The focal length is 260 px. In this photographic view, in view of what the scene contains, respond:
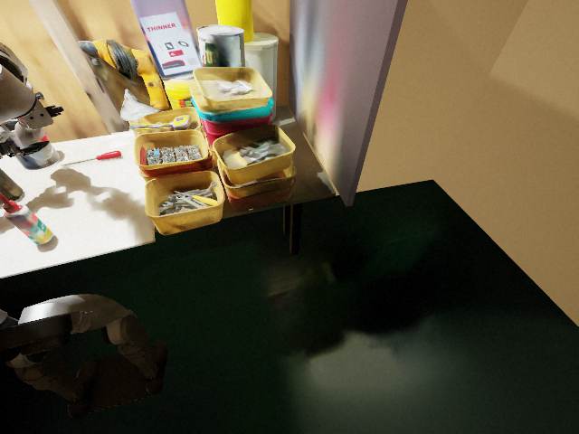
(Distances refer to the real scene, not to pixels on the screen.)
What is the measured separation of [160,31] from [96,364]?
133.1 cm

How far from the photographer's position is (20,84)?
16.33 inches

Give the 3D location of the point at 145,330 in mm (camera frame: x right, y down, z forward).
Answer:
(-544, 428, 991)

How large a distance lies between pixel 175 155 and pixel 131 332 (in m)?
0.626

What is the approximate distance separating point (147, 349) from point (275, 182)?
2.669 feet

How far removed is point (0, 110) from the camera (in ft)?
1.296

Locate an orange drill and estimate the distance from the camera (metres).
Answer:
(140, 64), 0.919 metres

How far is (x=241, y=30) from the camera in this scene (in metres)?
0.810

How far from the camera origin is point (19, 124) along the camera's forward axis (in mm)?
680

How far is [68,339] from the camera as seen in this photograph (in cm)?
63.8

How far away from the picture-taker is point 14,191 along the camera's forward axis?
776 mm

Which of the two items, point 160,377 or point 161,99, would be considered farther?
point 160,377

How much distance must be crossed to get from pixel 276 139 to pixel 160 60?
0.506 metres

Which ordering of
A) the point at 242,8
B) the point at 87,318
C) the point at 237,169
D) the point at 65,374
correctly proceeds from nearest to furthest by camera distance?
the point at 237,169, the point at 87,318, the point at 242,8, the point at 65,374

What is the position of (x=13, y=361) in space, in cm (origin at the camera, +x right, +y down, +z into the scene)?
(-85.4, 44.6, 81.2)

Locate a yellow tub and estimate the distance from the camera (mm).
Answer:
(152, 200), 762 mm

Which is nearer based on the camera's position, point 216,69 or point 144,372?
point 216,69

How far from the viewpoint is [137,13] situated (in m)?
0.805

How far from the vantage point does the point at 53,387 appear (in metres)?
0.937
